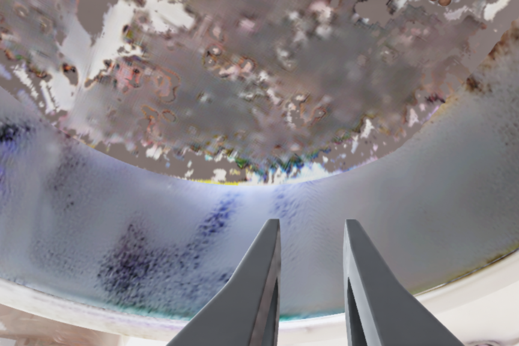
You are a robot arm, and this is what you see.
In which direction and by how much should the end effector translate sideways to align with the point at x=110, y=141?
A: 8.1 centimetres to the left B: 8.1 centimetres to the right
A
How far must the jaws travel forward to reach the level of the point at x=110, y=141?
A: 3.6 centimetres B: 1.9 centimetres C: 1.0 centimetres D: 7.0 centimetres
D
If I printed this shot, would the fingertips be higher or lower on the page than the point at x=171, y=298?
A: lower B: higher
B
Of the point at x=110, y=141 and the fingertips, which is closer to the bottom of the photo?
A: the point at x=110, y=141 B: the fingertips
B
